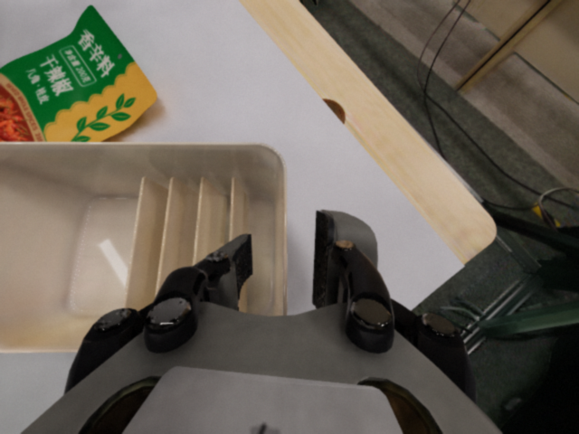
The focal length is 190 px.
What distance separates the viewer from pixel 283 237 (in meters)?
0.117

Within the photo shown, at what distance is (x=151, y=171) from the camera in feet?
0.533

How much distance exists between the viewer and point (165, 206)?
0.592 feet

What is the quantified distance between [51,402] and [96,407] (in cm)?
28.2

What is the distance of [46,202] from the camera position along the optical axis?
0.180 meters

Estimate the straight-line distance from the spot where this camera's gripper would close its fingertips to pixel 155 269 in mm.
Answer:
121

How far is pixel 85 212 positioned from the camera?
21.0 centimetres

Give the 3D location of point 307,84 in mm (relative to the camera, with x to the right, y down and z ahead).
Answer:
(23, -174, 253)

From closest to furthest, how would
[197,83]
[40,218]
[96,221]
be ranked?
[40,218], [96,221], [197,83]

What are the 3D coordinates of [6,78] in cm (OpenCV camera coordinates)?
(-34.1, -16.8, 23.3)

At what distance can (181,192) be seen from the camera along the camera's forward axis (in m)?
0.168

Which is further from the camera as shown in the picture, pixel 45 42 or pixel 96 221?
pixel 45 42

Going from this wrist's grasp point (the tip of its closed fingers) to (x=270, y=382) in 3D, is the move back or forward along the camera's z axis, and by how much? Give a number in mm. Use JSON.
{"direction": "back", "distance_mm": 95}

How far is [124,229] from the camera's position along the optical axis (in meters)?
0.209

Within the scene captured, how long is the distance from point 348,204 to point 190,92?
0.805 ft

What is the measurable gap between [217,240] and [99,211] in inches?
5.68

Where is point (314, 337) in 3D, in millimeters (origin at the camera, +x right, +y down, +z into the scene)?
(5, 26, 42)

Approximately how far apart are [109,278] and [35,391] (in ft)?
0.379

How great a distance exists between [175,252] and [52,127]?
0.750 feet

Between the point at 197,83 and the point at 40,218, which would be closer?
the point at 40,218

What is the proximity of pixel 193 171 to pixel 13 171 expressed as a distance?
0.140m

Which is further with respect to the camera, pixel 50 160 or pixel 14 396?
pixel 14 396

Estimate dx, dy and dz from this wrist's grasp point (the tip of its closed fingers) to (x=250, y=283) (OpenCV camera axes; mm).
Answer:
(-37, 52, 71)

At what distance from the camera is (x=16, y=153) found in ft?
0.446

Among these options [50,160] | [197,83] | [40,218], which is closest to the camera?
[50,160]

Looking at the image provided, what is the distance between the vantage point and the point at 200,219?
0.150 m

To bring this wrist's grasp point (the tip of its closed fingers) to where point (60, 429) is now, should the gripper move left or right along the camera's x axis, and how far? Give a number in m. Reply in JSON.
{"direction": "left", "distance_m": 0.029}
